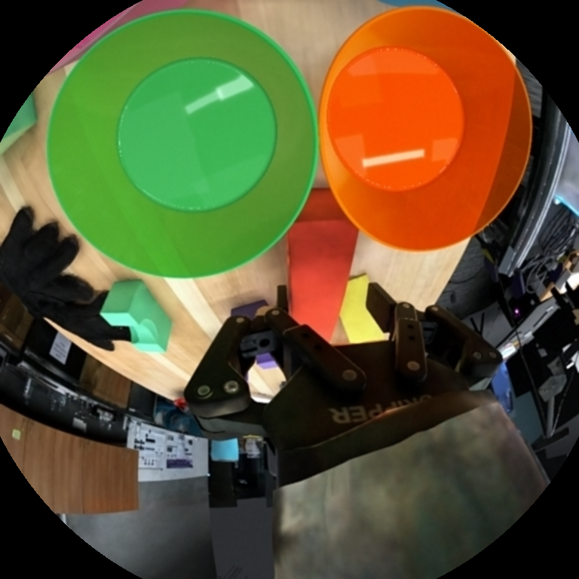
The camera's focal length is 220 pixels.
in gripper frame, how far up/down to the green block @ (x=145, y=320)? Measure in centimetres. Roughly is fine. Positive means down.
3

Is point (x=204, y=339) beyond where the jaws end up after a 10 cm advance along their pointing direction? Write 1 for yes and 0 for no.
0

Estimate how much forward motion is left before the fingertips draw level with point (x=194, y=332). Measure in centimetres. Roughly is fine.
6

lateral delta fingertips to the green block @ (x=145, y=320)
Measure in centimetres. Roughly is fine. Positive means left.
16

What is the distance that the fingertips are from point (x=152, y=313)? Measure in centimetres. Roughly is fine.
16

